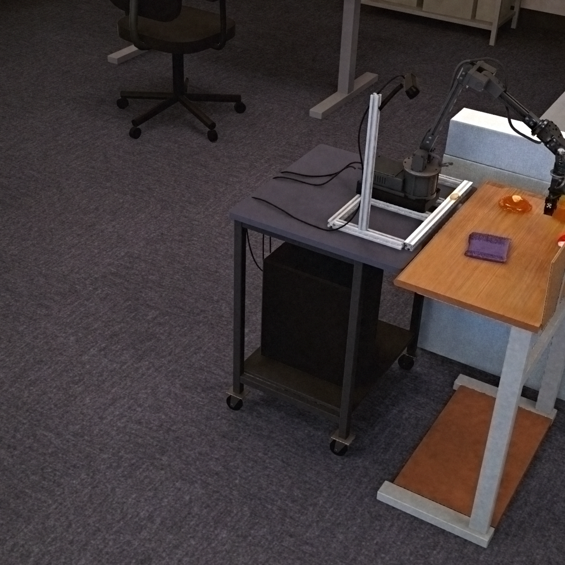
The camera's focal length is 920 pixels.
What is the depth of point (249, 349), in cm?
304.5
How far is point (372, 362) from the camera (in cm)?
276.0
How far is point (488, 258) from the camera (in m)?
2.21
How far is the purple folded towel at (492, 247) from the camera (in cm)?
219.4
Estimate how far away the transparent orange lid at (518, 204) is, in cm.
239.8
